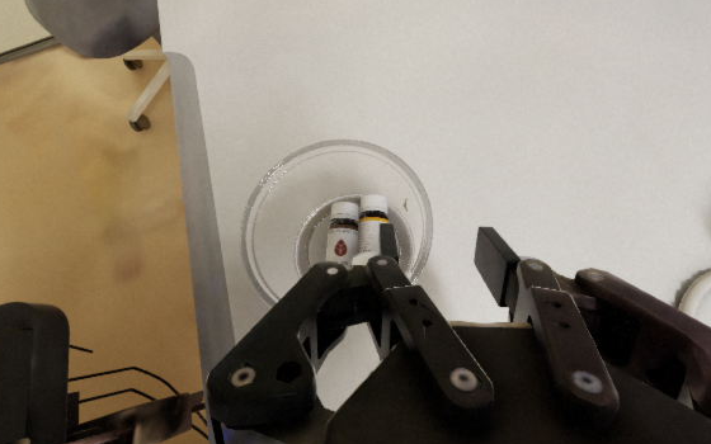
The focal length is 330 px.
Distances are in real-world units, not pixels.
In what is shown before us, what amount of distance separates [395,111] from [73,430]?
34.6 cm

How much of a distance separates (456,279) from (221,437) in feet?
0.65

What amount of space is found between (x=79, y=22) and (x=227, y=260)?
102.7 centimetres

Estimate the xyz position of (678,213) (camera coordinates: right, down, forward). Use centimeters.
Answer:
(24.5, -0.7, 23.6)

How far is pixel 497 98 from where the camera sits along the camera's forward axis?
0.29 meters

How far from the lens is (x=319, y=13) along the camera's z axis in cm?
35.6

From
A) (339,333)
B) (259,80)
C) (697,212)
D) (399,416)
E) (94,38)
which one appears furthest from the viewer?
(94,38)

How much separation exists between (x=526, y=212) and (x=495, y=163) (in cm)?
4.9

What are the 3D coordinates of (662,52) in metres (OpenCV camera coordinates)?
(0.283, -0.157, 0.275)

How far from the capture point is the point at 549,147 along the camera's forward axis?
26.7cm

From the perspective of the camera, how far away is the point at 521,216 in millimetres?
255

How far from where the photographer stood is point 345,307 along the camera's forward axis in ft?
0.39

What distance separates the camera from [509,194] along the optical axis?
0.26 meters

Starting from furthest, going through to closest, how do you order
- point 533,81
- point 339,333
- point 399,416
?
point 533,81
point 339,333
point 399,416

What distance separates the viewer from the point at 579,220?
0.25 metres

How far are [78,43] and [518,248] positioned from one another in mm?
1177

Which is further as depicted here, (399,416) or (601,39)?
(601,39)

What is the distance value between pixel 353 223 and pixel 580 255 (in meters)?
0.17

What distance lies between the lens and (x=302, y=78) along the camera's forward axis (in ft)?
1.09

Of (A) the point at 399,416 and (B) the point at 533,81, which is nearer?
(A) the point at 399,416

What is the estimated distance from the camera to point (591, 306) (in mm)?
112

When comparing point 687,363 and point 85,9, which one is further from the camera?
point 85,9

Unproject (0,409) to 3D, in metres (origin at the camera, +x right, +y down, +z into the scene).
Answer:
(-0.197, 0.103, 0.200)
